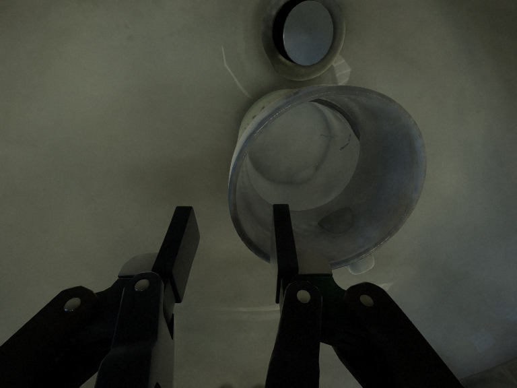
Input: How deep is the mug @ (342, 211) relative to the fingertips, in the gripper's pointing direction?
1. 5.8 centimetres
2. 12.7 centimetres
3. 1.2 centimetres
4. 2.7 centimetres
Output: 4. 2.7 centimetres
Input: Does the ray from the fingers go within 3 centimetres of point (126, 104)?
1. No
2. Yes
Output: 1. No
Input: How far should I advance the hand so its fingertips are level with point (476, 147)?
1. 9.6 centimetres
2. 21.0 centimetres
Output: 1. 9.6 centimetres
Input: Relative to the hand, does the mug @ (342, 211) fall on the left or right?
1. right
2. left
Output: 1. right
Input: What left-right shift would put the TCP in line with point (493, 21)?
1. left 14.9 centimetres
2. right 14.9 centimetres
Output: 2. right 14.9 centimetres
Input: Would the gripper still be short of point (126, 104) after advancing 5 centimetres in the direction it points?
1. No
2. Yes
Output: 2. Yes
